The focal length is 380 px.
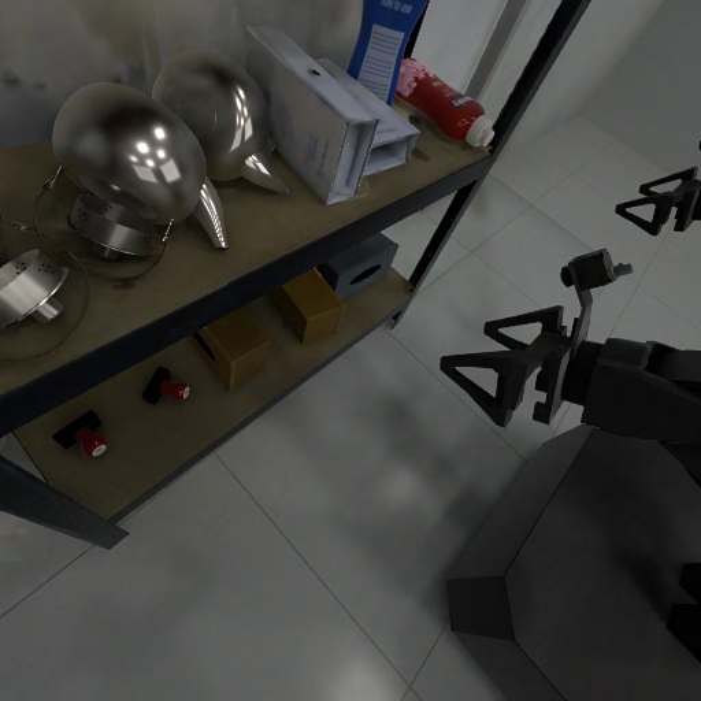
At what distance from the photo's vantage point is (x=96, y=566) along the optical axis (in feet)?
2.24

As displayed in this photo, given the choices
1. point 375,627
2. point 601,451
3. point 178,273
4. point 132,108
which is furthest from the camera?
point 601,451

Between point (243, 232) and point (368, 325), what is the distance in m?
0.54

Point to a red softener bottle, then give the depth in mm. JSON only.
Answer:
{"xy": [423, 95], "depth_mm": 683}

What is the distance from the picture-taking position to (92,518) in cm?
54.4

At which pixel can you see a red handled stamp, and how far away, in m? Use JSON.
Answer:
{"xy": [88, 423], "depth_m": 0.631}

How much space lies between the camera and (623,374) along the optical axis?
27.6 centimetres

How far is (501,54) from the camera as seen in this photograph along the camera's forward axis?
111.2cm

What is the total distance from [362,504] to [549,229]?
156.4cm

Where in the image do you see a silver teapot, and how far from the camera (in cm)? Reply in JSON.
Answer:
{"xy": [119, 167], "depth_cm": 31.0}

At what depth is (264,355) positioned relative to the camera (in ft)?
2.46

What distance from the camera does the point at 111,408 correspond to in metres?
0.68

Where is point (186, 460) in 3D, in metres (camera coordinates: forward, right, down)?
(0.670, -0.292, 0.197)

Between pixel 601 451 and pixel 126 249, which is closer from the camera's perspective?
pixel 126 249

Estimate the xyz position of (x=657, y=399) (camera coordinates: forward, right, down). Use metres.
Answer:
(0.268, 0.219, 0.035)

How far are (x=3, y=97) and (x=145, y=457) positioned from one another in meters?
0.53

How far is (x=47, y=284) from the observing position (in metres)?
0.29

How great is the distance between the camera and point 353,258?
0.90 m

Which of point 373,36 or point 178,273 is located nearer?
point 178,273

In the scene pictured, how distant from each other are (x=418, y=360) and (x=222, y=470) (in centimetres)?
62.0
